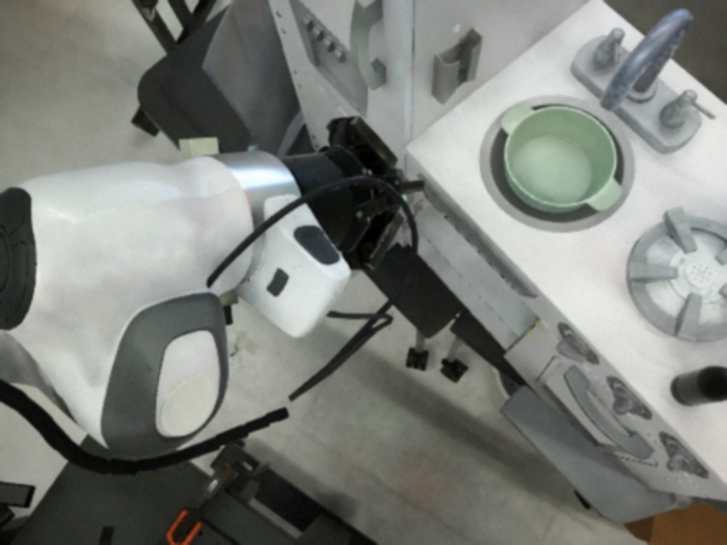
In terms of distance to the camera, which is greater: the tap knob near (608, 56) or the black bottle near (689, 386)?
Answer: the tap knob
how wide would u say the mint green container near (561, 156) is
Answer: 11.9 cm
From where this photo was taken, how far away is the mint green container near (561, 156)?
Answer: 72.5 cm
